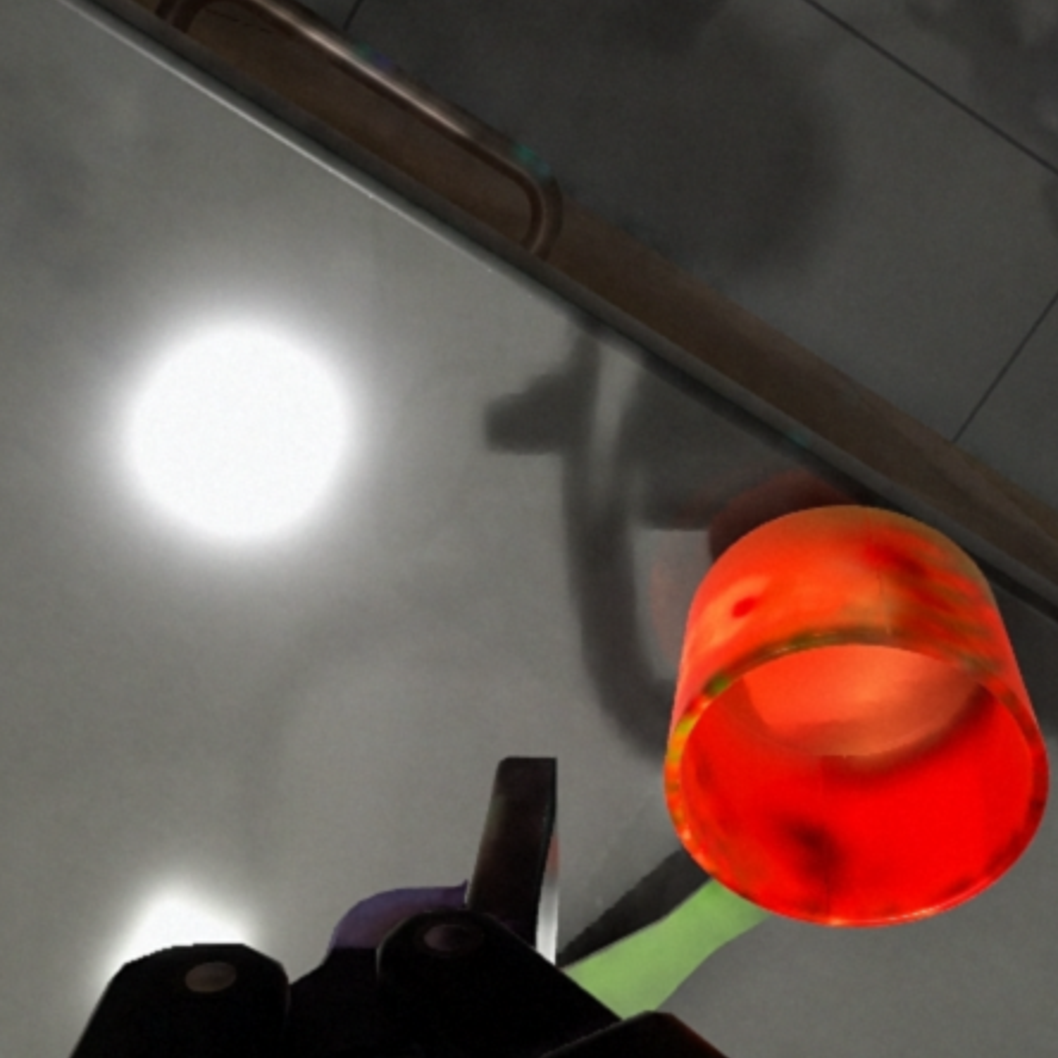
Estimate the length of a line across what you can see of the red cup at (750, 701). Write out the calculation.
Physical span ≈ 5.9 cm
Edge pixels: (707, 574), (826, 924)
Apparent span = √((826 − 707)² + (924 − 574)²) = 370 px
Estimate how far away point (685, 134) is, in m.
1.094
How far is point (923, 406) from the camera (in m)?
1.157
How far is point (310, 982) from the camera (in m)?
0.115
